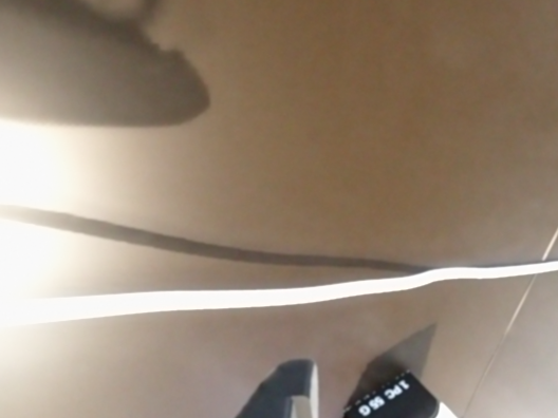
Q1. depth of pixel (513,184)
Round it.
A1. 17 centimeters

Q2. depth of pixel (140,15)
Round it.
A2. 8 centimeters

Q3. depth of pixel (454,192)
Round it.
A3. 15 centimeters

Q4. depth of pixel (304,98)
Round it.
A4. 10 centimeters

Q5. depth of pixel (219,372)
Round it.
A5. 13 centimeters

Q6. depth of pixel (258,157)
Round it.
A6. 10 centimeters

